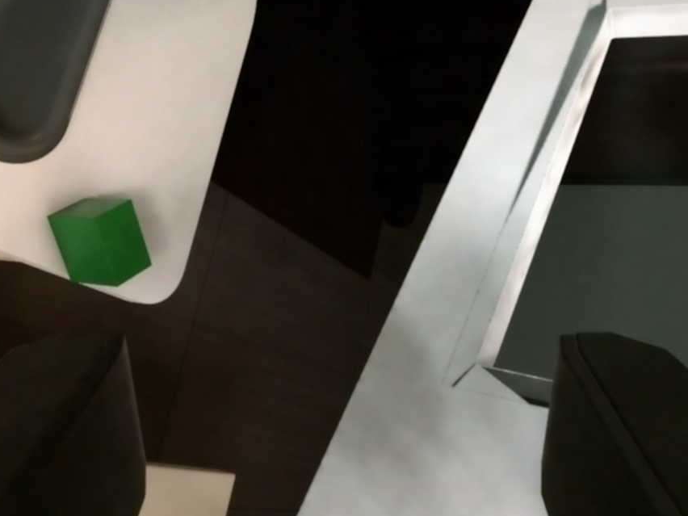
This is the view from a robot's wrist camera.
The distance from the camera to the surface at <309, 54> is 152.3 cm.
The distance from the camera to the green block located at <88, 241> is 37.1 cm.
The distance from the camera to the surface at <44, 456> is 6.5 cm.
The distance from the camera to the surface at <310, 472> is 163.3 cm.
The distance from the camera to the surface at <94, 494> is 7.5 cm.
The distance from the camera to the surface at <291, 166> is 149.1 cm.
